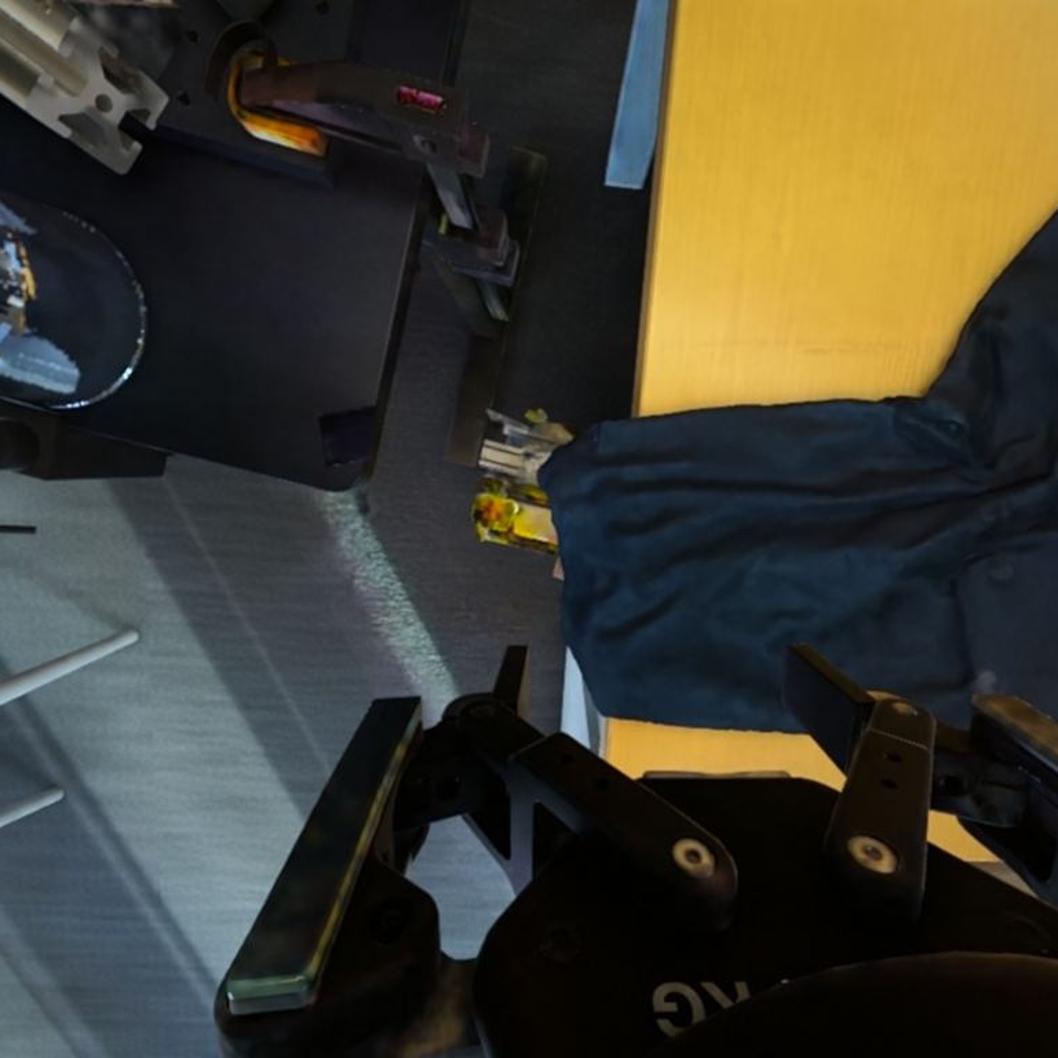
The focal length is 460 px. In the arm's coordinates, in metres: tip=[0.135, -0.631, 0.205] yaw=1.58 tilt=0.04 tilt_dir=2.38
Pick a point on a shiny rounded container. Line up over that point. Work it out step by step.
Shiny rounded container: at (83, 327)
Going straight down, the gripper lands at: (611, 578)
Offset right in the picture: about -0.238 m
Offset up in the picture: about 0.126 m
Picture right, in the arm's axes = (cos(yaw), sin(yaw)) = (cos(1.58), sin(1.58)) = (-0.009, 1.000)
Picture up, in the arm's axes = (-sin(yaw), cos(yaw)) = (-1.000, -0.009)
Move = offset right * picture right + offset up * picture up = -0.238 * (-0.009, 1.000) + 0.126 * (-1.000, -0.009) = (-0.124, -0.239) m
Target = tip + move = (0.135, -0.631) + (-0.124, -0.239) = (0.011, -0.870) m
Distance to move = sqrt((-0.124)^2 + (-0.239)^2) = 0.269 m
Lined up to begin with (within 0.02 m)? 0.269 >= 0.02, so no
